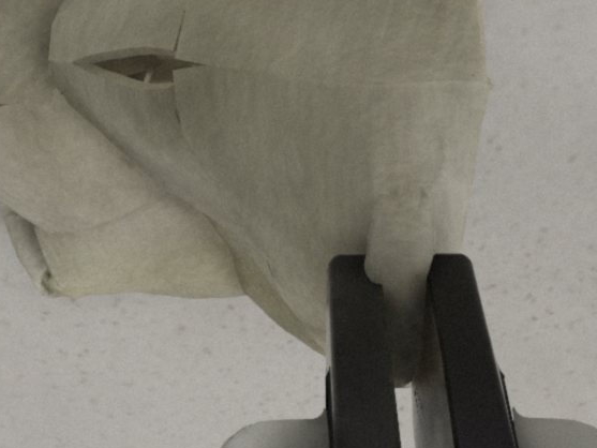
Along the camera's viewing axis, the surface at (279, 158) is 11.9 cm out.
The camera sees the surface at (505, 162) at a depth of 24.8 cm.
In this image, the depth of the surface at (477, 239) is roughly 26.6 cm.
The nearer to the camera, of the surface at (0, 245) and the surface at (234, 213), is the surface at (234, 213).
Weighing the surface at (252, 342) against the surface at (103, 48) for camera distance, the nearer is the surface at (103, 48).
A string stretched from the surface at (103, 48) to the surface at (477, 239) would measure 16.4 cm.
